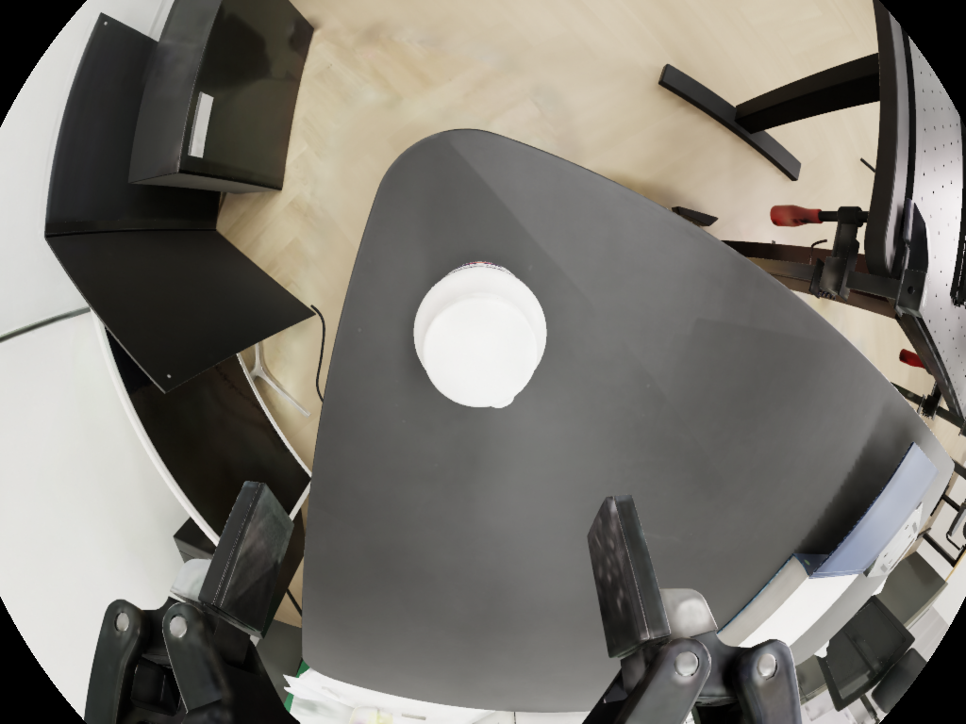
Fingertips to the spot at pixel (578, 643), what's the distance, in centimeters? Tell me briefly.
Answer: About 40.5 centimetres.
Teleop check — nudging the hand 2 centimetres forward, would it still be short of the spot at pixel (456, 392)?
Answer: yes
Does the spot at pixel (499, 419) lie closer than 30 centimetres to the tips of the claw?
Answer: yes
